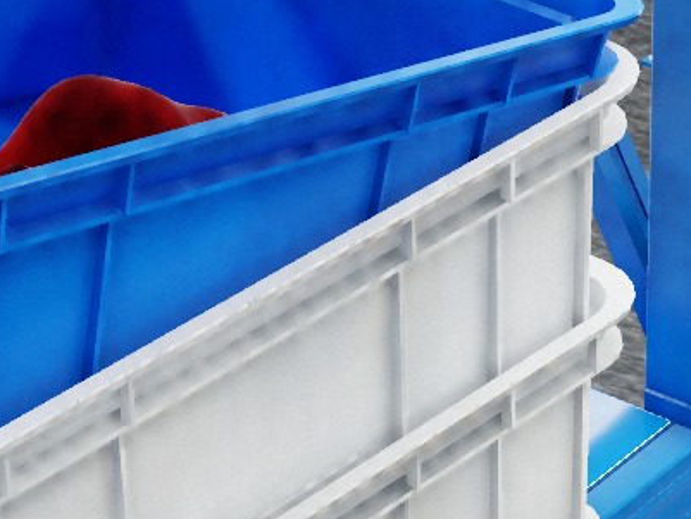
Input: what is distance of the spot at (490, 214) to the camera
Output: Close to 4.5 ft.
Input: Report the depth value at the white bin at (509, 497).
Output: Around 4.9 ft.
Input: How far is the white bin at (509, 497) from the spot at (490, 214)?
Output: Approximately 0.6 ft.
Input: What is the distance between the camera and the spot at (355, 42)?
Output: Looks like 5.0 ft.
